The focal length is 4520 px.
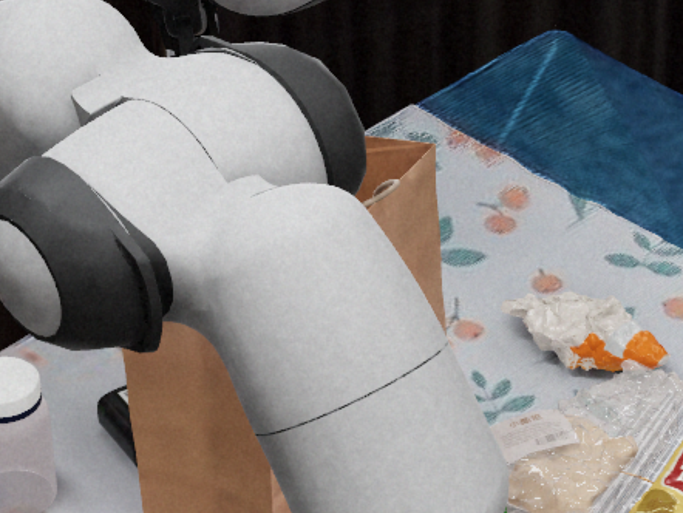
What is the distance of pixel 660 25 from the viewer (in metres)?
3.686

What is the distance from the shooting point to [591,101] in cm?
339.3

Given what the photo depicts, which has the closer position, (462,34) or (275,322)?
(275,322)

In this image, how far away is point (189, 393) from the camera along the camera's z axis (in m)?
2.856

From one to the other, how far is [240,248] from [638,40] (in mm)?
1467

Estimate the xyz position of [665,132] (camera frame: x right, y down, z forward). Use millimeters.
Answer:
(241, -93, 3357)

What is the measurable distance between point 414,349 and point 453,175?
3.463ft

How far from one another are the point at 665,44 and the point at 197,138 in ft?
4.648

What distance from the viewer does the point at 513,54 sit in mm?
3447

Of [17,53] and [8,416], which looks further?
[8,416]

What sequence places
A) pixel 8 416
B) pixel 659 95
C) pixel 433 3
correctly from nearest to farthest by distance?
1. pixel 8 416
2. pixel 659 95
3. pixel 433 3

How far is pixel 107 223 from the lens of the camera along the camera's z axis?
7.503ft

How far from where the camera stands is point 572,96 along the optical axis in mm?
3399

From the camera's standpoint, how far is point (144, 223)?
229.2 cm

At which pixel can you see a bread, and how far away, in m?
(577, 439), 2.988 m

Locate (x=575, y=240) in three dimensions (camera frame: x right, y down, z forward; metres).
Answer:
(0.168, -0.012, 3.249)

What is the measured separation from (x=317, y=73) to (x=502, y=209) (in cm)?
92.2

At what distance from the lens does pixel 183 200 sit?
2305 mm
